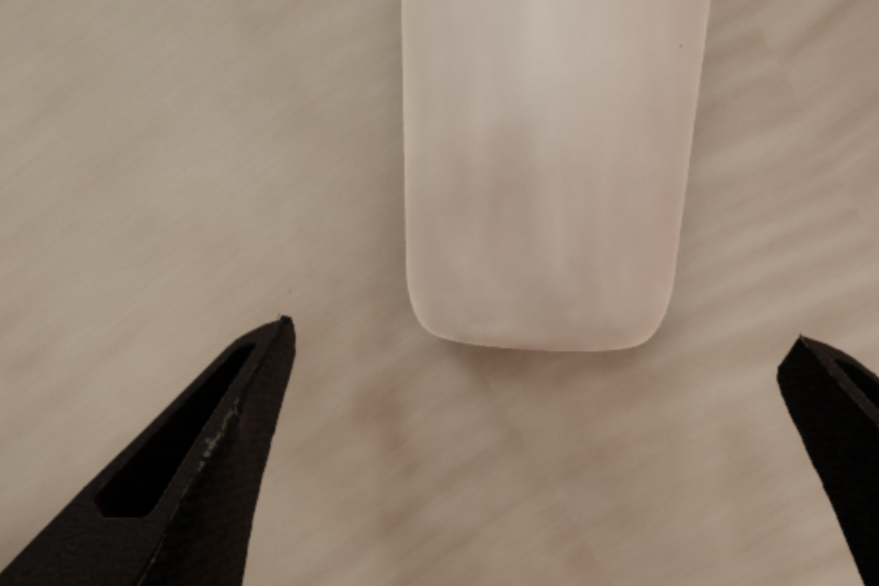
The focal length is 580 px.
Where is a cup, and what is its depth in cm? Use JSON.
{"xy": [504, 115], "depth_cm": 11.6}
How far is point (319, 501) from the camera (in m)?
0.195
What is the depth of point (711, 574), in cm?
19.9
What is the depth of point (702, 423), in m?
0.194
